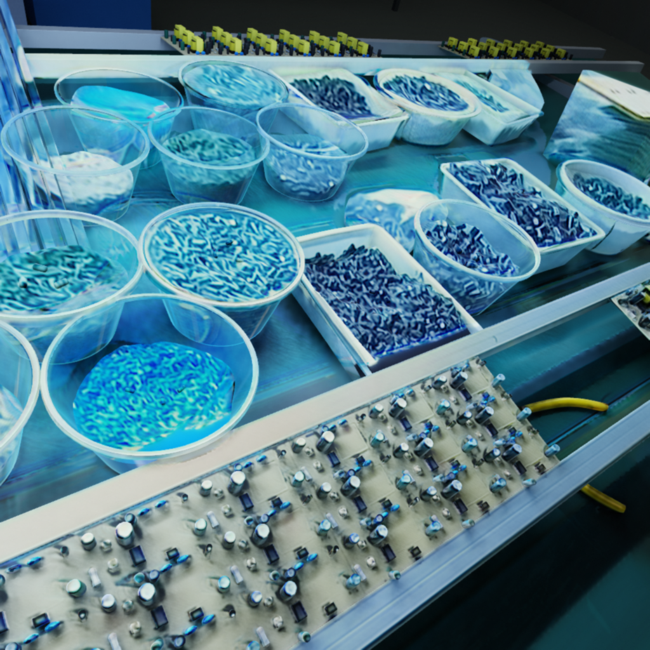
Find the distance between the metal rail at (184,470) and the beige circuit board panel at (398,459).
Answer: 151 millimetres.
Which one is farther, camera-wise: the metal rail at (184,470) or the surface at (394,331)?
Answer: The surface at (394,331).
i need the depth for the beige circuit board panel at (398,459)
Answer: 368 millimetres.
